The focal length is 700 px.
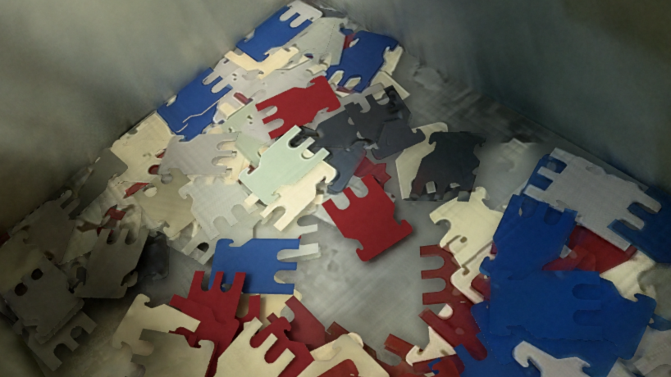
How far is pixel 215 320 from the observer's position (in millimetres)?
608

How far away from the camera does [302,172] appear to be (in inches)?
26.66

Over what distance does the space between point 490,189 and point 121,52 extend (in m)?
0.401

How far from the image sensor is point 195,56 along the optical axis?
0.793 meters

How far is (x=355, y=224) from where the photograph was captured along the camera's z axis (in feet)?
2.088

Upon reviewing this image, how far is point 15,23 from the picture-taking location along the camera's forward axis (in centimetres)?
63.9

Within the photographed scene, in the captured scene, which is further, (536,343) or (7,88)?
(7,88)

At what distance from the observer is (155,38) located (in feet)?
2.445

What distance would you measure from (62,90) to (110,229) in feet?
0.489

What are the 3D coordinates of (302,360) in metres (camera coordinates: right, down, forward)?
(-0.027, 0.139, 0.561)

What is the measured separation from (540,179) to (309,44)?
31.2 centimetres

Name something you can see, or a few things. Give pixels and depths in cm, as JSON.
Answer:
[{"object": "pale green plate", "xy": [274, 166], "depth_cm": 68.9}, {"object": "blue plate", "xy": [533, 241], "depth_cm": 56.9}, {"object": "cream plate", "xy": [294, 201], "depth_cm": 66.4}]

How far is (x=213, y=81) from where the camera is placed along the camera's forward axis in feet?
2.589

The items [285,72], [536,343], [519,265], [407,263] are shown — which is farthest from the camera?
[285,72]

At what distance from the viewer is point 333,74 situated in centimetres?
75.3

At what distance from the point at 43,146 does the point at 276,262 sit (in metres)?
0.290

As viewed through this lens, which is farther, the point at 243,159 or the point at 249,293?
the point at 243,159

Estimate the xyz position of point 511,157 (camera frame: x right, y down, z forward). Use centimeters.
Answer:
(15.9, -2.8, 63.8)
